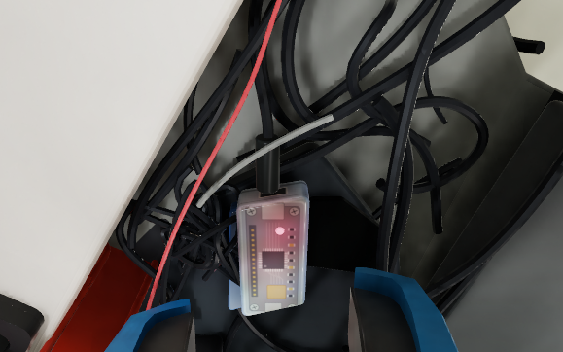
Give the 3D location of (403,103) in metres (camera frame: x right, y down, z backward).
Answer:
(0.043, -0.026, -0.148)

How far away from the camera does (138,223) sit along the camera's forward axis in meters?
0.189

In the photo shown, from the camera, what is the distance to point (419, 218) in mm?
222

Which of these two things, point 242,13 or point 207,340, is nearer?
point 242,13

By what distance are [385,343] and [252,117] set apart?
0.122 meters

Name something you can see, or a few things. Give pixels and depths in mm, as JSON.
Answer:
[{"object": "clear circuit box", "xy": [272, 241], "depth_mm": 180}]

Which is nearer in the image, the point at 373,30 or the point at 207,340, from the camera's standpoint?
the point at 373,30

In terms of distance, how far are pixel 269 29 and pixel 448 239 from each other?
0.165 m

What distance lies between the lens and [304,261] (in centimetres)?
18.5

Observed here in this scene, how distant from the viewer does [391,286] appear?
5.09 inches

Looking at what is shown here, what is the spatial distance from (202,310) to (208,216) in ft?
0.241

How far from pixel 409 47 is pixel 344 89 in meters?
0.037

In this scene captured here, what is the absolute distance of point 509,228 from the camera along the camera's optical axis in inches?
6.72

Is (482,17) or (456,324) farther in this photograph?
(456,324)

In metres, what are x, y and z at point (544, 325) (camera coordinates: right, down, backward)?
(0.127, 0.072, -0.200)

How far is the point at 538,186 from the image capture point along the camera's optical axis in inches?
6.47

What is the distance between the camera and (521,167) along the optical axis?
0.589 ft

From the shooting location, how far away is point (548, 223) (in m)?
0.174
